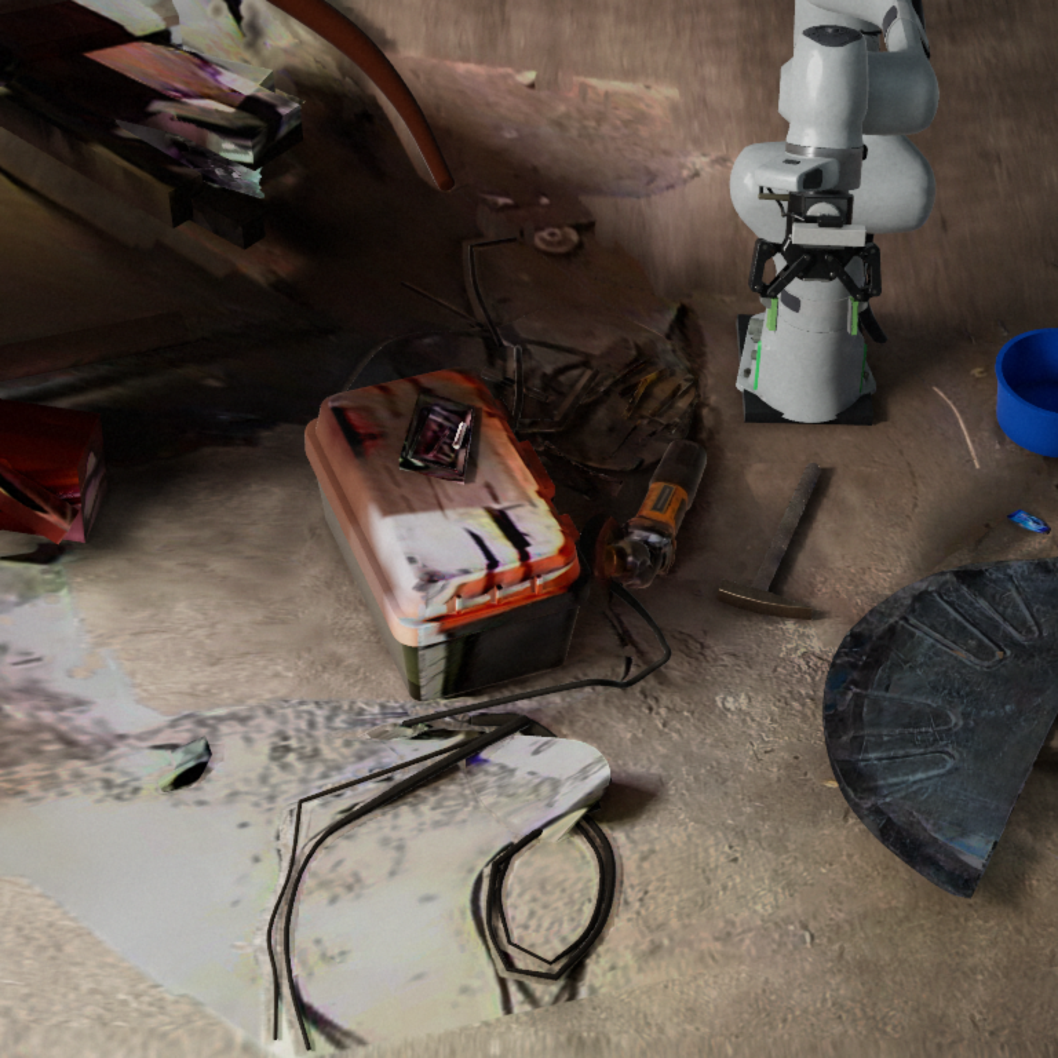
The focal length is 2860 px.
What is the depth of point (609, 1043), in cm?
306.6
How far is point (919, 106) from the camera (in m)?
3.282
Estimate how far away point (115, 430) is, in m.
3.742
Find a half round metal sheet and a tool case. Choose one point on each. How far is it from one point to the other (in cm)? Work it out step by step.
Half round metal sheet: at (896, 679), depth ≈ 341.3 cm
Tool case: at (509, 616), depth ≈ 333.7 cm
Offset in the image plane ≈ 46.8 cm
Depth offset = 341.3 - 333.7 = 7.6 cm
Total distance = sqrt(offset in the image plane^2 + depth offset^2) = sqrt(46.8^2 + 7.6^2) = 47.4 cm
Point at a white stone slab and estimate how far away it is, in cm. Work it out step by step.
Location: (543, 776)
Edges: (496, 816), (572, 740)
Apparent size = sqrt((572 - 496)^2 + (816 - 740)^2) = 107 px
Actual size ≈ 12.9 cm
Depth = focal length * actual size / apparent size = 2860 * 12.9 / 107 = 344.8 cm
